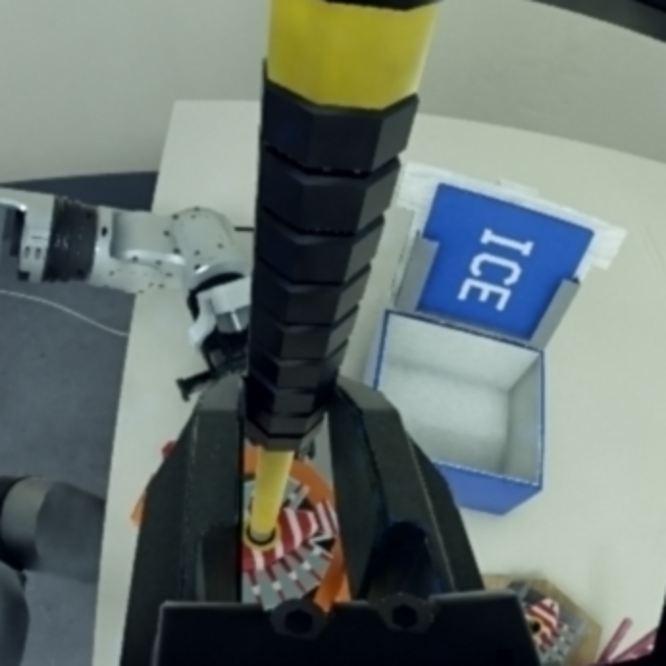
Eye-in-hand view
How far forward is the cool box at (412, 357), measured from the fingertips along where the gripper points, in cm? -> Around 27.1 centimetres.
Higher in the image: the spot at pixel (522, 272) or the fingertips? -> The spot at pixel (522, 272).
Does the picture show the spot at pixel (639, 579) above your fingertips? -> No.
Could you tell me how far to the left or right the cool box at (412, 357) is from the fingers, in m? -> 0.128 metres to the right.
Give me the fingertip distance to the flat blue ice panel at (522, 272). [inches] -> Around 11.7 inches.
